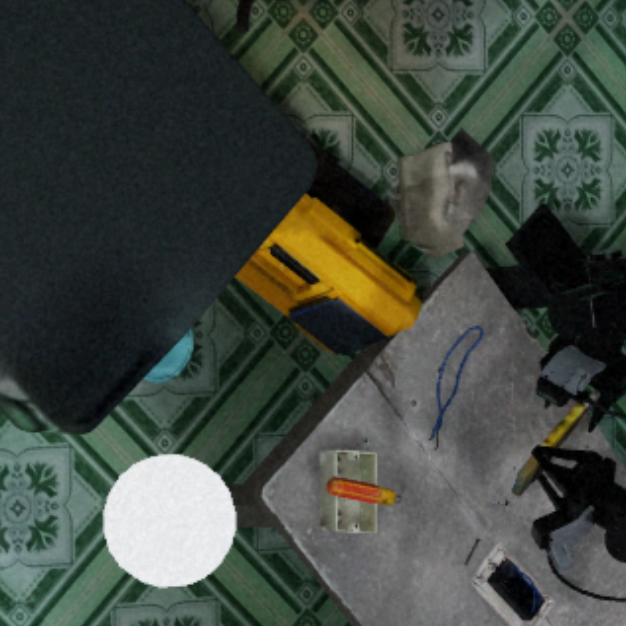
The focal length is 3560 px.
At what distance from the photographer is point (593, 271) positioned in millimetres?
4541

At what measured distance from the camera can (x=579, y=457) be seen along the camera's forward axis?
14.476 feet

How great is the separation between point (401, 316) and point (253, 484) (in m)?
0.30

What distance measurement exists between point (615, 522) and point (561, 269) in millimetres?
463

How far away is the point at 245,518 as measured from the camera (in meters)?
4.57

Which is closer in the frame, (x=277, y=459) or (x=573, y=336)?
(x=573, y=336)

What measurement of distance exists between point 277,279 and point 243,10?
34.0cm

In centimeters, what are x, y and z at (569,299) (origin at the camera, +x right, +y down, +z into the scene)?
(30.9, -1.7, 427.6)

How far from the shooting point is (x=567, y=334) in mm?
4290

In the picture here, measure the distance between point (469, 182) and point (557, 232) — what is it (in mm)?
231

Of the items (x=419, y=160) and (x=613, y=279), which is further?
(x=419, y=160)

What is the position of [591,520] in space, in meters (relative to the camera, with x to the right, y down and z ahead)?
(0.345, 0.257, 4.405)

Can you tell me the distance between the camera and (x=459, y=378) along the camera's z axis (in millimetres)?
4555

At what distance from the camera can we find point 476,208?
15.955 ft

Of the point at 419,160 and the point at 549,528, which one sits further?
the point at 419,160

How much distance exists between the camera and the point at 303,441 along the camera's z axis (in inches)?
174.53

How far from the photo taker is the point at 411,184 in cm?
480.1

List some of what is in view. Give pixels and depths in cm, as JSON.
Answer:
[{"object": "electrical switch faceplate", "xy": [522, 601], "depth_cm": 457.7}]
